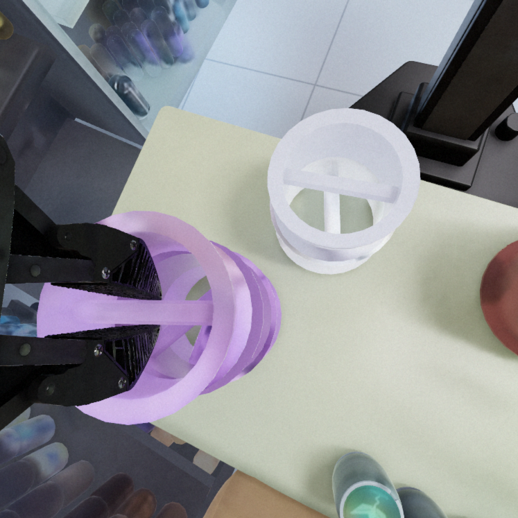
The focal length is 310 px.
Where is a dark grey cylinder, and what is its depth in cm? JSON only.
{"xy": [363, 510], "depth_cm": 27.4}
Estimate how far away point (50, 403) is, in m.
0.099
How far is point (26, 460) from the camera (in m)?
0.513
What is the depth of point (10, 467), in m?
0.481
